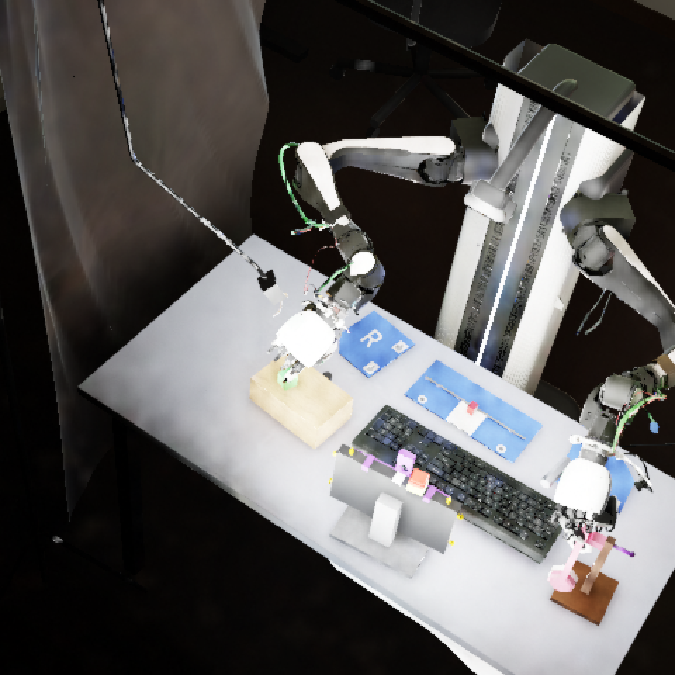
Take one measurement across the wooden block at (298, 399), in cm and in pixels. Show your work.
Actual size ≈ 13.2 cm
Edge pixels: (281, 423), (320, 372)
Size in the image = √((320 - 281)² + (423 - 372)²) = 64 px
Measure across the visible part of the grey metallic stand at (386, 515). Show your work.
Actual size ≈ 25.5 cm
Edge pixels: (330, 487), (448, 547)
Size in the image = √((448 - 330)² + (547 - 487)²) = 132 px
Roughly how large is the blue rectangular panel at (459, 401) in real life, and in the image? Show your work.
Actual size ≈ 27.6 cm
Edge pixels: (420, 376), (527, 444)
Size in the image = √((527 - 420)² + (444 - 376)²) = 127 px
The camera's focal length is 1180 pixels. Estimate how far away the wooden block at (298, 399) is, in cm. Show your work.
Depth = focal length · actual size / size in the image = 1180 · 13.2 / 64 = 243.4 cm
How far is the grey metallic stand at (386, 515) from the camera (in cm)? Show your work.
Depth = focal length · actual size / size in the image = 1180 · 25.5 / 132 = 228.0 cm
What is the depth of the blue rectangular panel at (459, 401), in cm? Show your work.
Depth = focal length · actual size / size in the image = 1180 · 27.6 / 127 = 256.4 cm
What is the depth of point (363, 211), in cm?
399.3
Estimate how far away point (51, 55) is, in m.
2.163
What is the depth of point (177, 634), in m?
2.914
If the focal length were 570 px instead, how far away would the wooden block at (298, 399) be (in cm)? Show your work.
Depth = focal length · actual size / size in the image = 570 · 13.2 / 64 = 117.6 cm
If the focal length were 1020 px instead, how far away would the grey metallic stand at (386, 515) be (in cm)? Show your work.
Depth = focal length · actual size / size in the image = 1020 · 25.5 / 132 = 197.0 cm
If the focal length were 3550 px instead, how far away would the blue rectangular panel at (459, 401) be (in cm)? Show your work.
Depth = focal length · actual size / size in the image = 3550 · 27.6 / 127 = 771.5 cm
